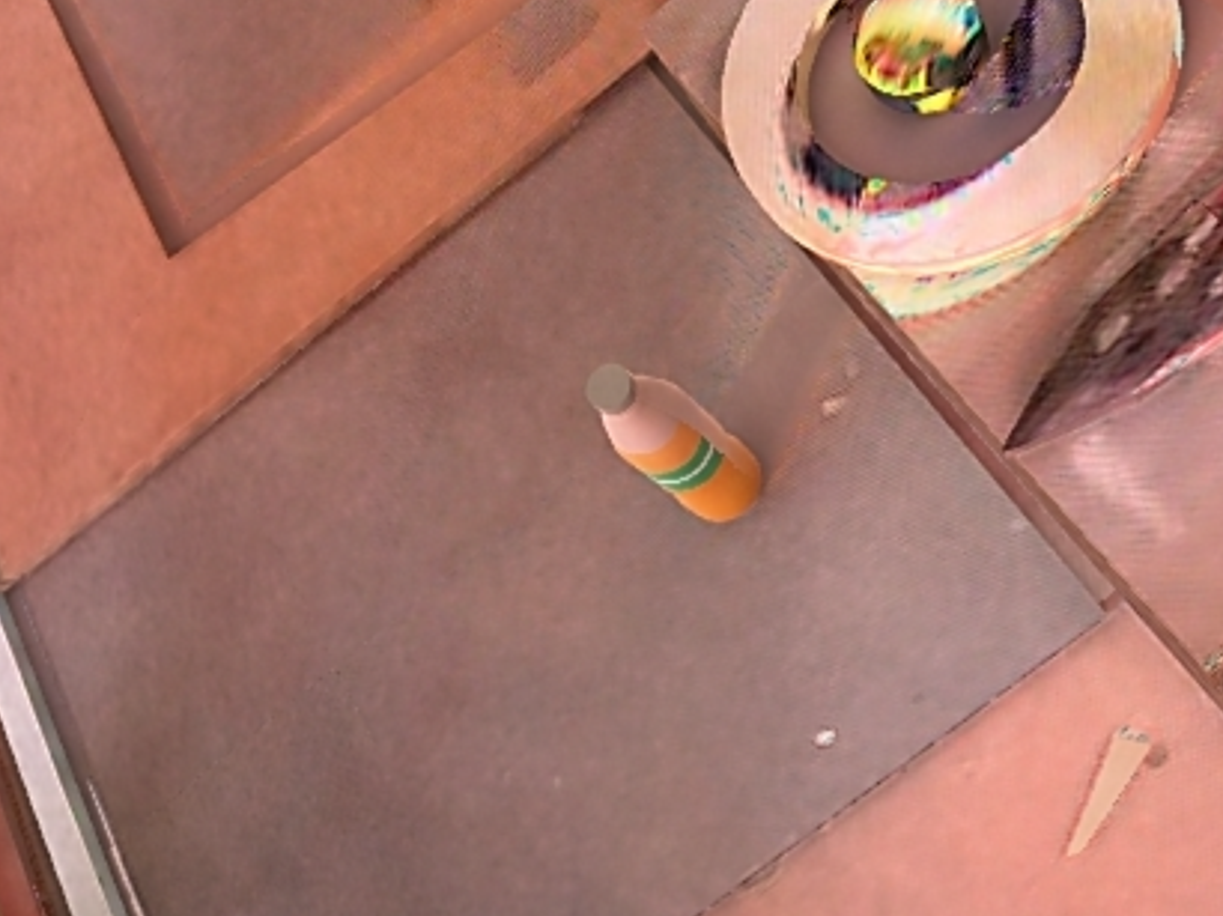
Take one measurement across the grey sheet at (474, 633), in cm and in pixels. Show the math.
Real span ≈ 68.4 cm
Edges: (119, 895), (876, 339)
Apparent span = √((876 − 119)² + (895 − 339)²) = 939 px
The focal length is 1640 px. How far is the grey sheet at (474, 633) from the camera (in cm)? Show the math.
Depth = focal length × real span ÷ apparent span = 1640 × 68.4 ÷ 939 = 119.5 cm
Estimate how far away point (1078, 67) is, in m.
0.898
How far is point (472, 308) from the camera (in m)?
1.255
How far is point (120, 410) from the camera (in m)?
1.368
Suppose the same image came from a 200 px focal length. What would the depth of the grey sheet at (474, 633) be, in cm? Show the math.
Depth = focal length × real span ÷ apparent span = 200 × 68.4 ÷ 939 = 14.6 cm
